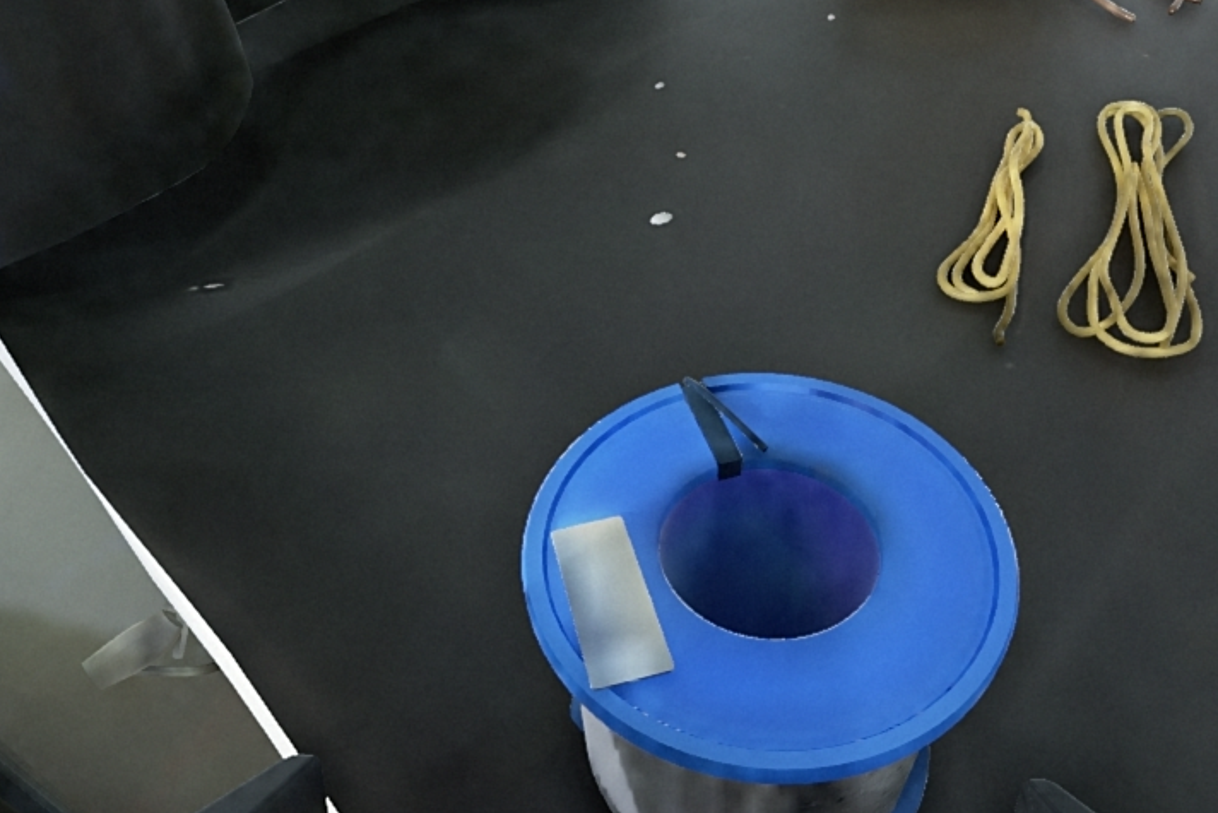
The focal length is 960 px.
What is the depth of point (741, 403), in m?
0.109
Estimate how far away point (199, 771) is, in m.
0.606
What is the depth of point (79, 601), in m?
0.474
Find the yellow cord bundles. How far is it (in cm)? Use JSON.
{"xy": [1152, 199], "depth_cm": 20.6}
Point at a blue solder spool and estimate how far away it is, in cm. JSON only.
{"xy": [748, 654], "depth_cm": 8.8}
